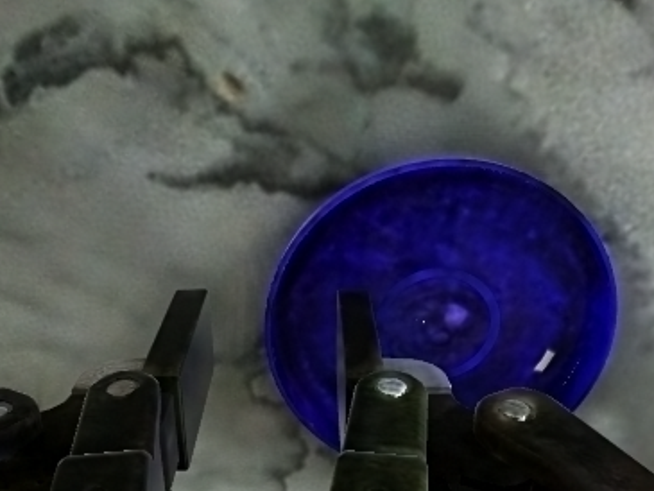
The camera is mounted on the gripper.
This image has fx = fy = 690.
The distance between the camera and pixel (36,470) comes out to 10 cm.
distance from pixel (253,350) to pixel (301,205) is roughly 4 cm
The camera is separated from pixel (301,205) by 17 cm.
Ranking pixel (396,368) and pixel (253,350) by depth, the farther comes out as pixel (253,350).
